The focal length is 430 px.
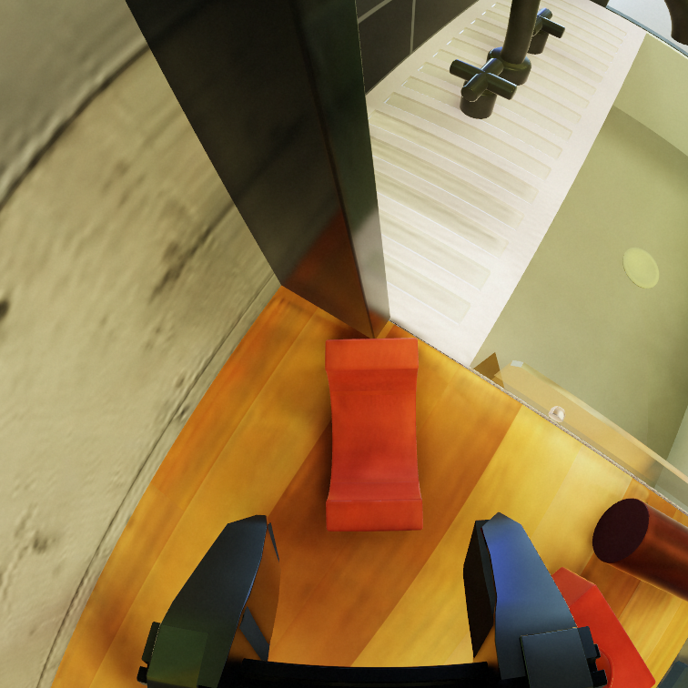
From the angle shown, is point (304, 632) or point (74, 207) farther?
point (304, 632)

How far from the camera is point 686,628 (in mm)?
116

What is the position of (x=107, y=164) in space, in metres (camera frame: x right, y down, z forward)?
(-0.047, -0.036, 0.071)

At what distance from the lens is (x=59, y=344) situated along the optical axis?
3.30 inches

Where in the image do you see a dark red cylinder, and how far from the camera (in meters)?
(664, 562), 0.106 meters

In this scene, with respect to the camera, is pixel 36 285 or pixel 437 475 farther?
pixel 437 475

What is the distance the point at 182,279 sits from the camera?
11.6cm

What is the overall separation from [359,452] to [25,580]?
129 millimetres

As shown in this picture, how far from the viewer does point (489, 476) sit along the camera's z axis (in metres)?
0.148

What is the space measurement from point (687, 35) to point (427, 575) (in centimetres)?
25.3

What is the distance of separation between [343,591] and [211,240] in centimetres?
13.0

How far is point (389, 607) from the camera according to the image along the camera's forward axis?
13.8 cm

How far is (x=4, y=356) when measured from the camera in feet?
0.228

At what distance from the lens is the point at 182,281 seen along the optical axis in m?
0.116

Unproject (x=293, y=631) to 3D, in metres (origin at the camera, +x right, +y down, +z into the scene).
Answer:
(-0.022, 0.110, 0.138)

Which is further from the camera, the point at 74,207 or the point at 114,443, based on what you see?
the point at 114,443

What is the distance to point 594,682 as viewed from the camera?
0.183 ft
